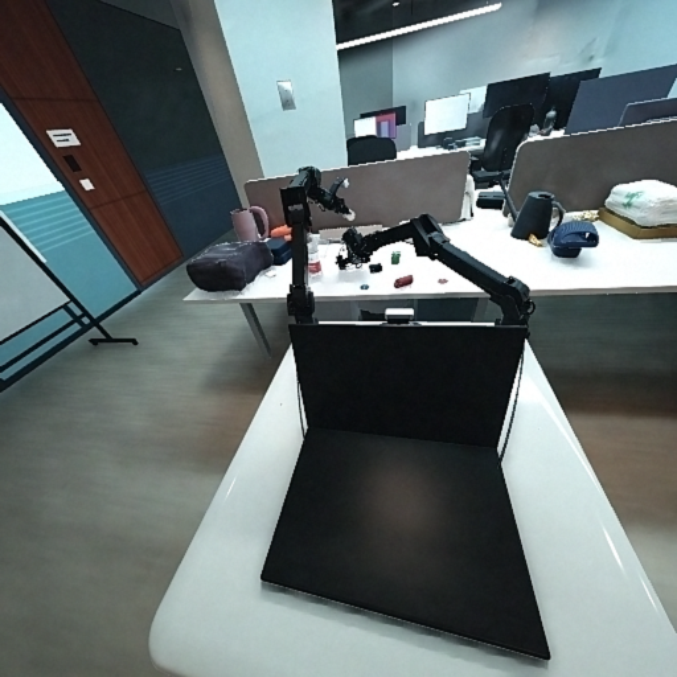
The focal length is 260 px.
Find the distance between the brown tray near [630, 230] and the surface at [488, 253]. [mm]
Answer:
Approximately 544 millimetres
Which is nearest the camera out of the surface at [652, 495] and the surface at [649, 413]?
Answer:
The surface at [652, 495]
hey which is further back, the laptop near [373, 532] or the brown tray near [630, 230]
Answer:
The brown tray
